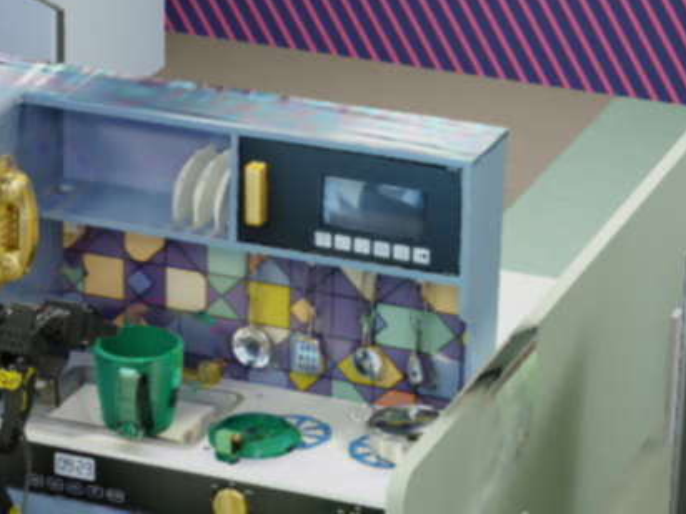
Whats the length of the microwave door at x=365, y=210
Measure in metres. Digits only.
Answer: 0.24
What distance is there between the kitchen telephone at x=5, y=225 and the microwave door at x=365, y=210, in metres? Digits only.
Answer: 0.40
